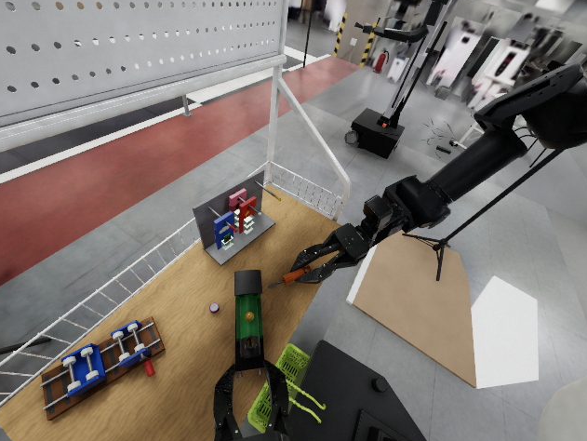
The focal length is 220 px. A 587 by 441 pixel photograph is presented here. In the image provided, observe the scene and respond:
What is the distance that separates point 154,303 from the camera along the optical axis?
0.417 meters

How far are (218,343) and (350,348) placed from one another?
1152mm

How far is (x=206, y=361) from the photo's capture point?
37.2 cm

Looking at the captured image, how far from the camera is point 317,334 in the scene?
4.276ft

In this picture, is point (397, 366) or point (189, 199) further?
point (189, 199)

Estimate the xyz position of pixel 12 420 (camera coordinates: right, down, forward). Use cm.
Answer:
(-39.2, 28.1, 29.0)

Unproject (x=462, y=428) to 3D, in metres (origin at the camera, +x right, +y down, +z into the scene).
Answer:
(0.903, 1.120, 1.126)

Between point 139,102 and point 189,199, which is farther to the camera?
point 189,199

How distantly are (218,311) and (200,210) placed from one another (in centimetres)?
20.3

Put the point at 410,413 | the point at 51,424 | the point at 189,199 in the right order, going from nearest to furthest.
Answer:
1. the point at 51,424
2. the point at 410,413
3. the point at 189,199

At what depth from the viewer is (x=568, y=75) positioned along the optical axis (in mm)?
334

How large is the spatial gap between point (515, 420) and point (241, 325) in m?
1.848

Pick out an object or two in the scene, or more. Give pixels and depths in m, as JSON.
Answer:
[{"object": "blue slab", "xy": [220, 233], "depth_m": 0.436}, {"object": "track", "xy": [126, 351], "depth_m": 0.354}, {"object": "green toy locomotive", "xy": [252, 314], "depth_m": 0.356}]

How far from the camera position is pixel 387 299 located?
4.971 feet

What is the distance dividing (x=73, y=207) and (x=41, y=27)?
1.962 metres

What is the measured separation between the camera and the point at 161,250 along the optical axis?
147.5 cm

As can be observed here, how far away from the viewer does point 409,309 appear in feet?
4.904

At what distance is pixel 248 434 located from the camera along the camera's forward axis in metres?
0.970
